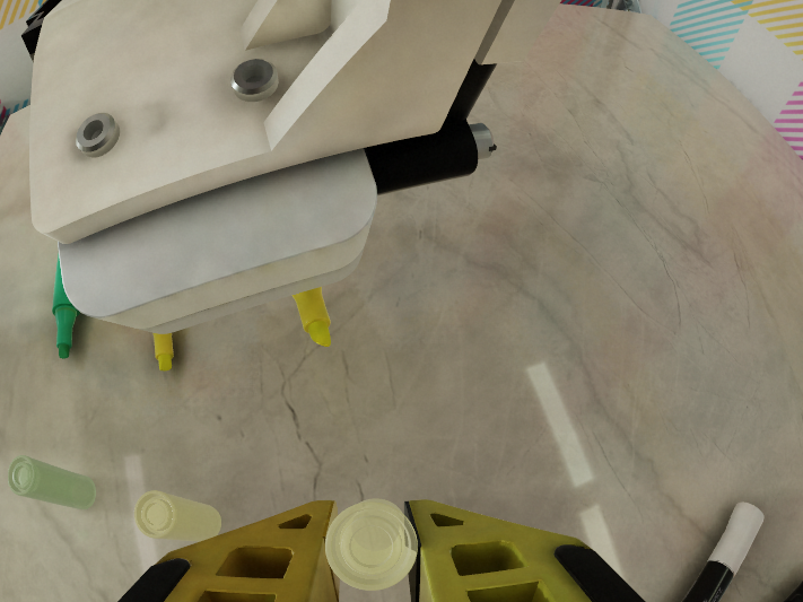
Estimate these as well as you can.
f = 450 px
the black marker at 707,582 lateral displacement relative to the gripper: 5.2 inches right
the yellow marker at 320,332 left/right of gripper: left
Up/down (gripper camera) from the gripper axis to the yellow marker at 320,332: up
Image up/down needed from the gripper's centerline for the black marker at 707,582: down
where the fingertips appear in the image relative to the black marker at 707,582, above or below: above
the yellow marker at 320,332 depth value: 4.9 inches
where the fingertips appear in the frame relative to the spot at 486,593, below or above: above
